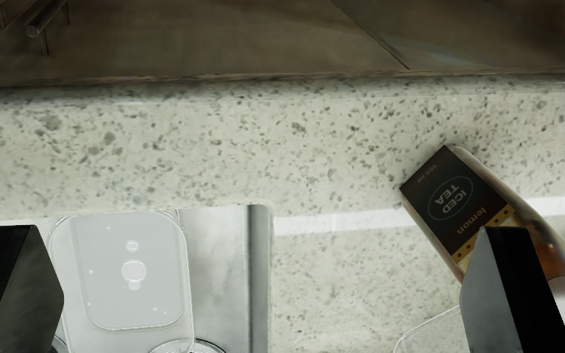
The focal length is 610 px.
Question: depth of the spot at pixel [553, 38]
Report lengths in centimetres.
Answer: 69.2

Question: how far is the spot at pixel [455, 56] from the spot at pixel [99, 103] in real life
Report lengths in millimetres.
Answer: 373

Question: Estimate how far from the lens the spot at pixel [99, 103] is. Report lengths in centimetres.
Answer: 40.9

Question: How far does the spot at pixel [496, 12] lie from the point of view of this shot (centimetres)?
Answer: 81.4

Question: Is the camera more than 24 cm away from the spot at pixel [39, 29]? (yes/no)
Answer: yes

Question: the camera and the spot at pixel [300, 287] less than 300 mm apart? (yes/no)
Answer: no

